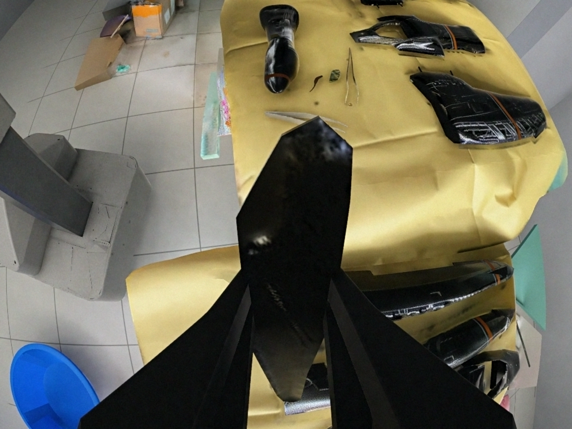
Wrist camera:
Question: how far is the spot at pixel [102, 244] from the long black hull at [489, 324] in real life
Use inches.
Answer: Roughly 36.7 in.

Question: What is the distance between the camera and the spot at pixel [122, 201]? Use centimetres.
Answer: Roughly 72.1 cm.

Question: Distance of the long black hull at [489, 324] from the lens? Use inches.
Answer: 9.6 in.

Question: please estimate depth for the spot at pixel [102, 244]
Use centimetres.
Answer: The depth is 66.4 cm.

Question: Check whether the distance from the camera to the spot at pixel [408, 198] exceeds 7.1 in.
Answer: yes

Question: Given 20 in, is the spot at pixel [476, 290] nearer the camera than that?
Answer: yes

